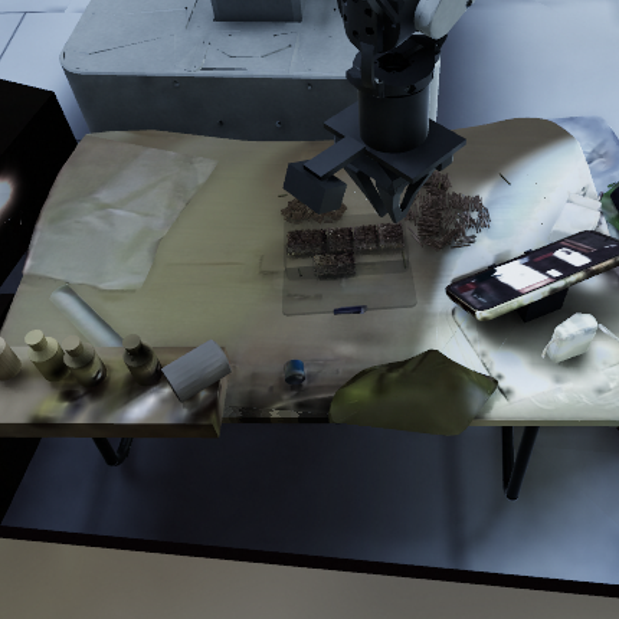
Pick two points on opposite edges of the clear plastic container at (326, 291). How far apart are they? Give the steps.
Actual size ~ 11.7 cm
Edge pixels: (285, 268), (408, 260)
Size in pixels = sqrt((408 - 285)**2 + (268 - 260)**2) = 123 px
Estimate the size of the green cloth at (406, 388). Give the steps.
Actual size ~ 12.0 cm
Edge pixels: (347, 381), (489, 398)
Size in pixels = sqrt((489 - 347)**2 + (398 - 381)**2) = 143 px
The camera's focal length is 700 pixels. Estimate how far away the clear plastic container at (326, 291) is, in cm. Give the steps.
Distance = focal length * actual size / size in pixels = 700 * 11.7 / 123 = 66.6 cm
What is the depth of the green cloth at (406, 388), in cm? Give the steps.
Distance = focal length * actual size / size in pixels = 700 * 12.0 / 143 = 58.7 cm
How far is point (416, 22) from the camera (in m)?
0.465
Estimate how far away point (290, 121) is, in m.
0.925
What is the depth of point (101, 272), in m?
0.684
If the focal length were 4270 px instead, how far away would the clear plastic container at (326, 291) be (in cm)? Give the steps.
Distance = focal length * actual size / size in pixels = 4270 * 11.7 / 123 = 406.2 cm
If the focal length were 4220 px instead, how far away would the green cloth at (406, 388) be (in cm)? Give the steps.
Distance = focal length * actual size / size in pixels = 4220 * 12.0 / 143 = 354.1 cm
